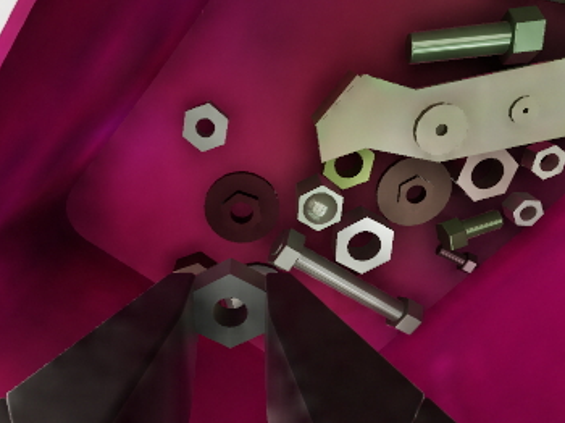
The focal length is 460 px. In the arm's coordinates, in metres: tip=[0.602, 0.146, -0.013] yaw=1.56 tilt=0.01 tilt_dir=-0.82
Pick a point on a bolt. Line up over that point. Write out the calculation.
Bolt: at (522, 23)
Going straight down, the gripper lands at: (237, 174)
Offset right in the image ≈ 0.069 m
Offset up in the image ≈ 0.041 m
Image right, in the arm's axes = (cos(yaw), sin(yaw)) = (cos(1.56), sin(1.56)) = (0.011, 1.000)
Image up, in the arm's axes = (-sin(yaw), cos(yaw)) = (-1.000, 0.011)
Move = offset right * image right + offset up * image up = 0.069 * (0.011, 1.000) + 0.041 * (-1.000, 0.011) = (-0.040, 0.069) m
Goal = tip + move = (0.602, 0.146) + (-0.040, 0.069) = (0.562, 0.215) m
Length of the move = sqrt((-0.040)^2 + 0.069^2) = 0.080 m
Lined up before moving (within 0.02 m)? 0.080 >= 0.02, so no
